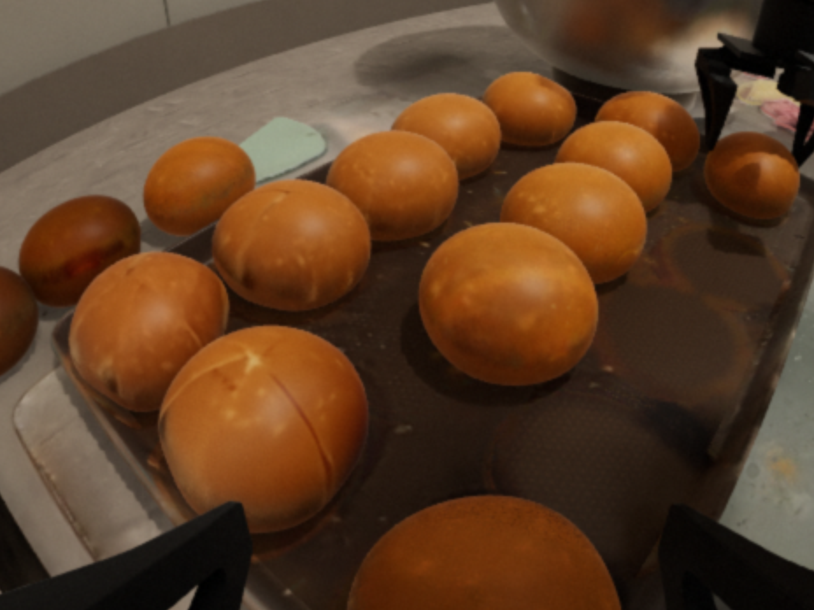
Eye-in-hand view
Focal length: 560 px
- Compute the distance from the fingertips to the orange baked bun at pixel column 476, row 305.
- 6.7 in, roughly.
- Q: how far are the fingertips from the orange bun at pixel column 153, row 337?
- That's about 8.5 in.
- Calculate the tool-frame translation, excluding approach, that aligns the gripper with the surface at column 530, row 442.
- To center the surface at column 530, row 442 on the tool axis, the gripper moves 1.3 in right and 2.9 in down.
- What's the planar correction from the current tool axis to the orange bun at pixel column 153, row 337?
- The gripper should go 6.2 in left and 0.7 in down.
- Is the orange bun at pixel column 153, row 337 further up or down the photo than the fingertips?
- In the photo, the orange bun at pixel column 153, row 337 appears further up.
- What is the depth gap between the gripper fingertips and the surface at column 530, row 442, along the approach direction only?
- 5.8 in from the fingertips.
